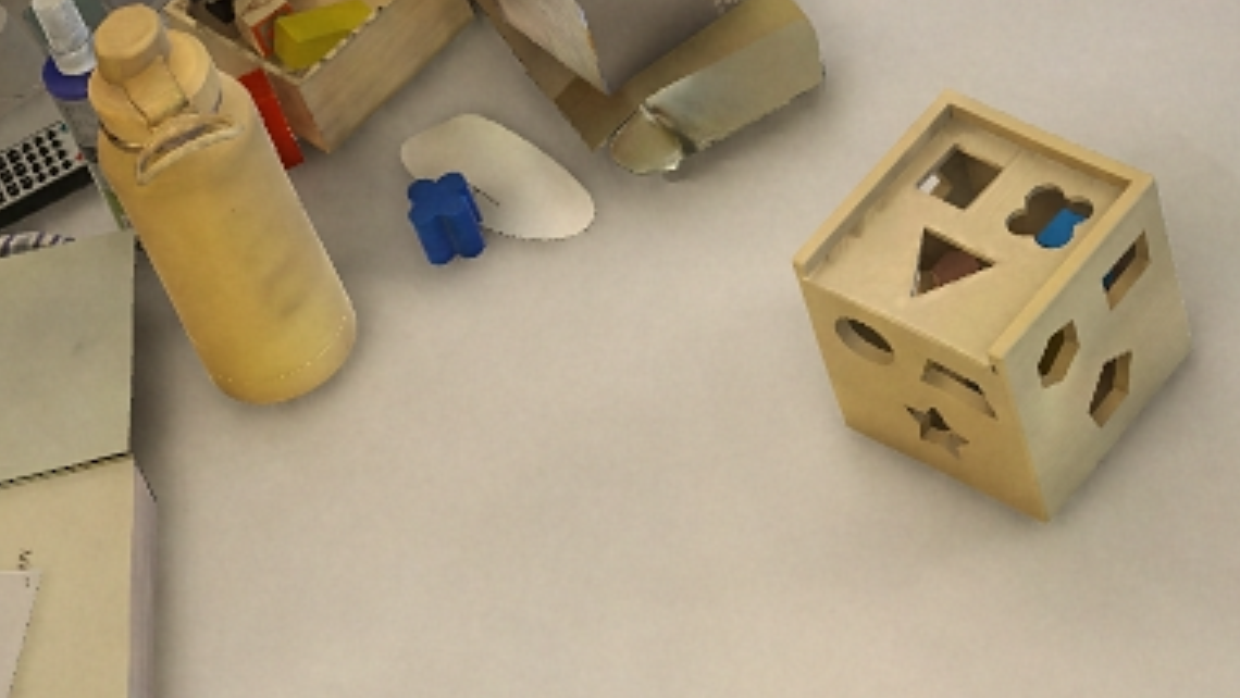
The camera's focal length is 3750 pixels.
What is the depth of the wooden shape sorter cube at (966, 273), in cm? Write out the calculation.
Real size ~ 19.7 cm
Opposite edges: (858, 185), (1137, 413)
Size in the image = sqrt((1137 - 858)**2 + (413 - 185)**2) = 360 px
Distance from the camera = focal length * real size / size in the image = 3750 * 19.7 / 360 = 205.2 cm
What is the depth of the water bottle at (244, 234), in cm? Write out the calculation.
Real size ~ 9.0 cm
Opposite edges: (160, 277), (303, 205)
Size in the image = sqrt((303 - 160)**2 + (277 - 205)**2) = 160 px
Distance from the camera = focal length * real size / size in the image = 3750 * 9.0 / 160 = 210.9 cm
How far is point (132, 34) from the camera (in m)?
2.018
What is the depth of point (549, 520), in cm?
207.7
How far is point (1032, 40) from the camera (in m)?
2.218
